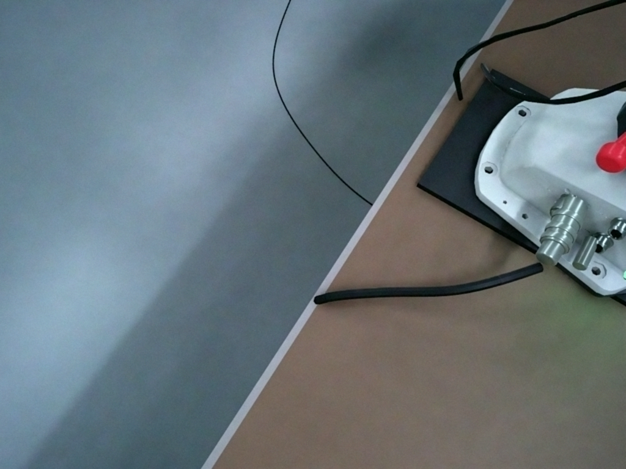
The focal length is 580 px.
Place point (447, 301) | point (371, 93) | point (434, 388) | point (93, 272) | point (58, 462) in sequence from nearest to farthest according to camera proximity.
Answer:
point (434, 388) < point (447, 301) < point (58, 462) < point (93, 272) < point (371, 93)

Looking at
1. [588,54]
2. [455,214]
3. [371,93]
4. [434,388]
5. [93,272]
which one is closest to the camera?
[434,388]

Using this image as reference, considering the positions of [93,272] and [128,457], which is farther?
[93,272]

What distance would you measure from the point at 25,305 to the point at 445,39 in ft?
4.07

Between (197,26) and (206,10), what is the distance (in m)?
0.06

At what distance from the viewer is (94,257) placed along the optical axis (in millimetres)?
1275

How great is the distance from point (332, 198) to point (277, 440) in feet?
3.08

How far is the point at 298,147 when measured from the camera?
141.8cm

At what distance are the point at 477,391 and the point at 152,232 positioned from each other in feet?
3.18

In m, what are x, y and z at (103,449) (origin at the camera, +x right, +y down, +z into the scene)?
(-0.406, 0.418, 1.120)

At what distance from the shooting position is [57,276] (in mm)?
1253

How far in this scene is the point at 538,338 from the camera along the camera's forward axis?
0.51m

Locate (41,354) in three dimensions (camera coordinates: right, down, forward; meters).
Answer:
(-0.556, 0.246, 1.185)

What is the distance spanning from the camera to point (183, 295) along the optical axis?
125.2 centimetres

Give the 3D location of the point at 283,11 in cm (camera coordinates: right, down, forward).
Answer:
(-8.0, -61.3, 158.9)

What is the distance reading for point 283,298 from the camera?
1.26m

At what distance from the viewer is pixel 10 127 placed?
139.5 centimetres

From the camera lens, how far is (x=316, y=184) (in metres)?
1.38

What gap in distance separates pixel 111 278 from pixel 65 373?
0.21 metres

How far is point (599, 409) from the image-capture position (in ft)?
1.61

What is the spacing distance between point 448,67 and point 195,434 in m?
1.11

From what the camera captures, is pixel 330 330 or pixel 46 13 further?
pixel 46 13

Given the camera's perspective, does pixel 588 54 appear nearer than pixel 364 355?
No
